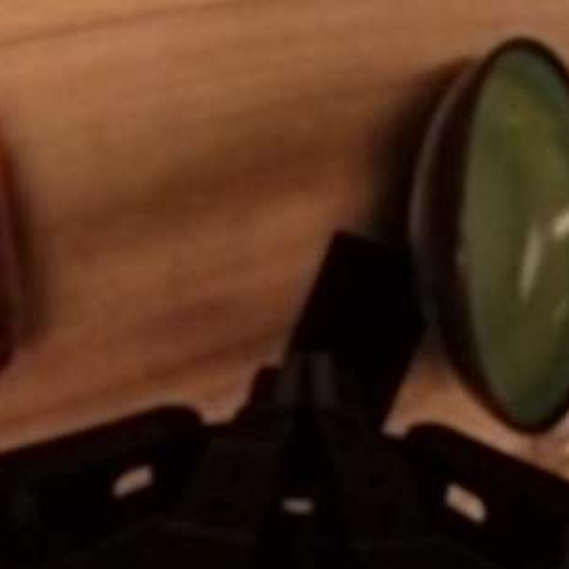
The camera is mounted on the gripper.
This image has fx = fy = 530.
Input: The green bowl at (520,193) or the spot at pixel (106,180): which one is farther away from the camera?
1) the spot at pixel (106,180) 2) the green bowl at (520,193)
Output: 2)
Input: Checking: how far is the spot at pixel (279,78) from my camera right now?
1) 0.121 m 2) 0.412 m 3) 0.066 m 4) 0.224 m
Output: 4)
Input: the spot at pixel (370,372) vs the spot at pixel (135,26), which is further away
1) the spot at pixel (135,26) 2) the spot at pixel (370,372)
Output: 2)
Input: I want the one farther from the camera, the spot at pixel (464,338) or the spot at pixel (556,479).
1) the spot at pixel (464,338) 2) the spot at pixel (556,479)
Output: 1)
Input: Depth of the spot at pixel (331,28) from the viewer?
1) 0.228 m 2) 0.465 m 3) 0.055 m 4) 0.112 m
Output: 1)
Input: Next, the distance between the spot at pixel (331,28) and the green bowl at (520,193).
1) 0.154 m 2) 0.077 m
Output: 1)
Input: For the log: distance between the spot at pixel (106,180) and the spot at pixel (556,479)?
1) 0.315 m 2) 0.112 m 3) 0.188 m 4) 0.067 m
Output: 3)
